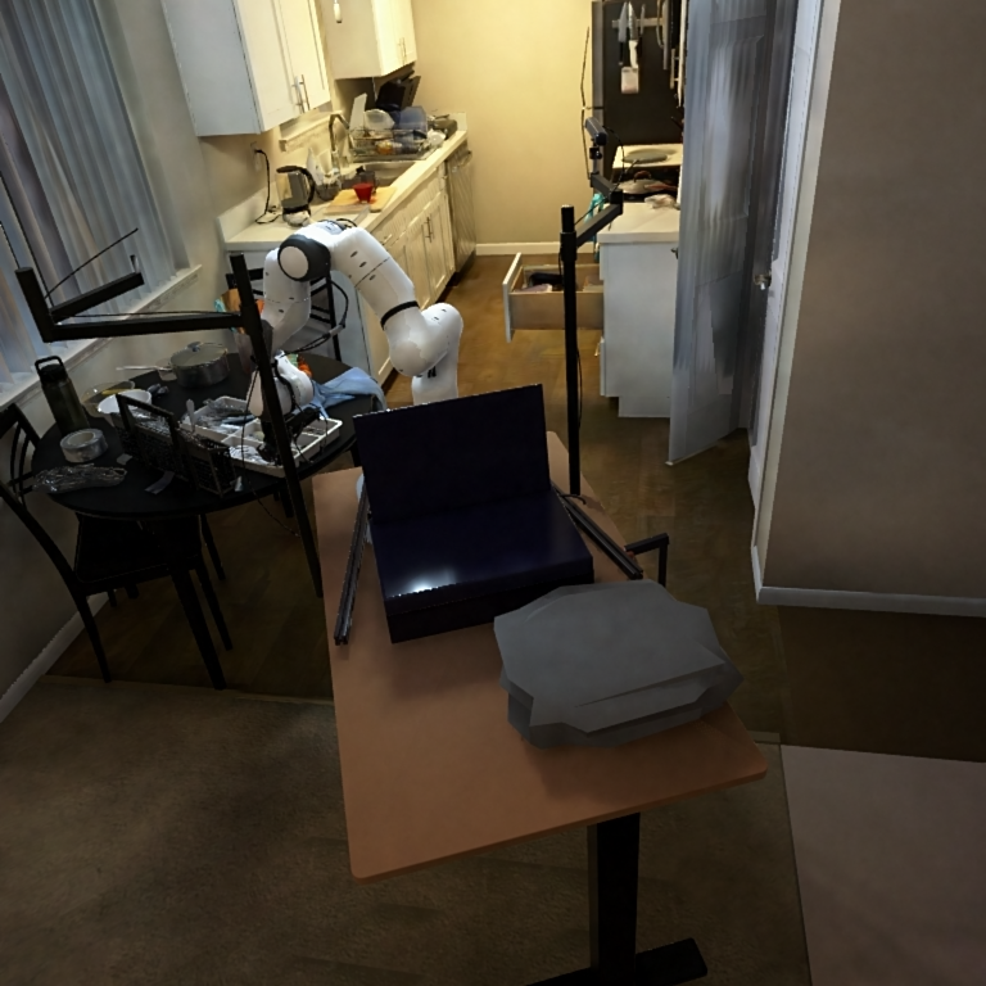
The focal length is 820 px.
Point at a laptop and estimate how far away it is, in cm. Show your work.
Location: (461, 537)
Edges: (451, 399), (490, 592)
Size in pixels = sqrt((490 - 451)**2 + (592 - 399)**2) = 197 px
Physical size ~ 40.7 cm
Distance = focal length * physical size / size in pixels = 820 * 40.7 / 197 = 169.4 cm
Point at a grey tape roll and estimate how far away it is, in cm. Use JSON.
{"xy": [76, 444], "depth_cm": 246.5}
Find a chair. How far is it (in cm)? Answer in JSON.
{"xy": [111, 557], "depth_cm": 252.2}
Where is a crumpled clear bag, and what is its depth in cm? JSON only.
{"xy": [71, 480], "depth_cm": 233.5}
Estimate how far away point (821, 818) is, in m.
2.098
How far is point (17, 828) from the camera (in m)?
2.260
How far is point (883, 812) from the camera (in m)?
2.099
